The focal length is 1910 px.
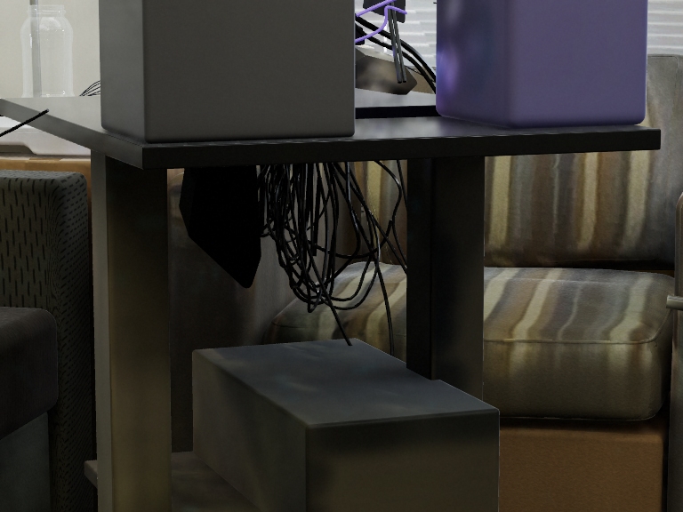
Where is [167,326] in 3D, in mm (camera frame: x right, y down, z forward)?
(-196, 80, 2155)

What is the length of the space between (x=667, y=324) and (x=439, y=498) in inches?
26.55

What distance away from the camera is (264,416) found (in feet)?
7.188

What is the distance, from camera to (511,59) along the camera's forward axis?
1.948m

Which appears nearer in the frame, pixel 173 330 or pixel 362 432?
pixel 362 432

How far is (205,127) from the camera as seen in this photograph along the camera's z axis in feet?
5.972

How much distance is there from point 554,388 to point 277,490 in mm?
558

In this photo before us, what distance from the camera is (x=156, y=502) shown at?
2179 millimetres

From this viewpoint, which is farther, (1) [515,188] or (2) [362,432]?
(1) [515,188]

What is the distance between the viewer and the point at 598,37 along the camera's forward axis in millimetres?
1976

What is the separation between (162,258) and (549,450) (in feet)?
2.399

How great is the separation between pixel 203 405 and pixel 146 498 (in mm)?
273

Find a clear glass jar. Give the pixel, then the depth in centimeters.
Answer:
[43, 79], 307.5 centimeters

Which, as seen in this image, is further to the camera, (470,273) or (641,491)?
(641,491)

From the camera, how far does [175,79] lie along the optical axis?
1.803 m

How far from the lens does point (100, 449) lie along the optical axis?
220.4cm

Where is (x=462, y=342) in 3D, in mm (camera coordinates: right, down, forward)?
(145, 104, 2287)

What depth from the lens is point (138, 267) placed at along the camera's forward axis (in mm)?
2133
